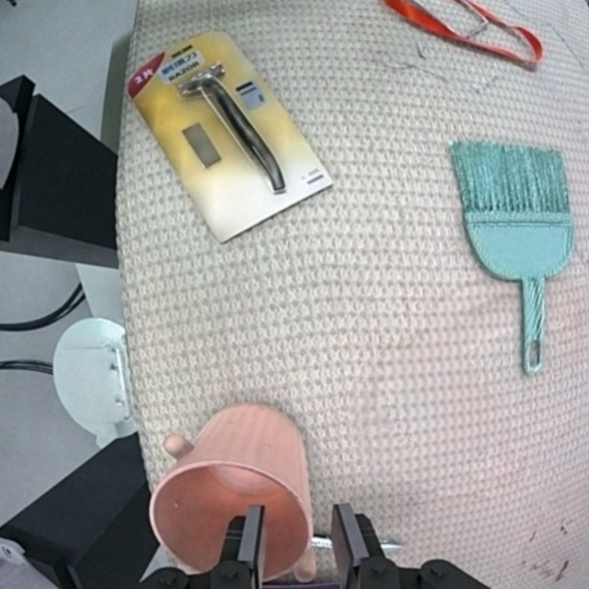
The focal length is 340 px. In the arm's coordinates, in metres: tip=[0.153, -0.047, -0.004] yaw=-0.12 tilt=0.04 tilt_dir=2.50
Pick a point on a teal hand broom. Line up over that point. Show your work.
Teal hand broom: at (520, 179)
Going straight down, the gripper lands at: (298, 456)
Error right in the image ≈ 0.182 m
Error up in the image ≈ 0.190 m
Image right, in the arm's axes = (cos(yaw), sin(yaw)) = (cos(-0.12), sin(-0.12)) = (0.993, -0.120)
Image up, in the arm's axes = (-sin(yaw), cos(yaw)) = (0.120, 0.993)
Move = error right * image right + error up * image up = 0.182 * (0.993, -0.120) + 0.190 * (0.120, 0.993) = (0.204, 0.167) m
Goal = tip + move = (0.153, -0.047) + (0.204, 0.167) = (0.357, 0.120) m
Length of the move = sqrt(0.204^2 + 0.167^2) = 0.264 m
Lined up before moving (within 0.02 m)? 0.264 >= 0.02, so no
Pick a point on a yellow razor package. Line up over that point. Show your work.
Yellow razor package: at (233, 175)
Going straight down, the gripper lands at: (298, 456)
Error right in the image ≈ -0.046 m
Error up in the image ≈ 0.181 m
Image right, in the arm's axes = (cos(yaw), sin(yaw)) = (cos(-0.12), sin(-0.12)) = (0.993, -0.120)
Image up, in the arm's axes = (-sin(yaw), cos(yaw)) = (0.120, 0.993)
Move = error right * image right + error up * image up = -0.046 * (0.993, -0.120) + 0.181 * (0.120, 0.993) = (-0.024, 0.185) m
Goal = tip + move = (0.153, -0.047) + (-0.024, 0.185) = (0.129, 0.138) m
Length of the move = sqrt((-0.024)^2 + 0.185^2) = 0.187 m
Lined up before moving (within 0.02 m)? 0.187 >= 0.02, so no
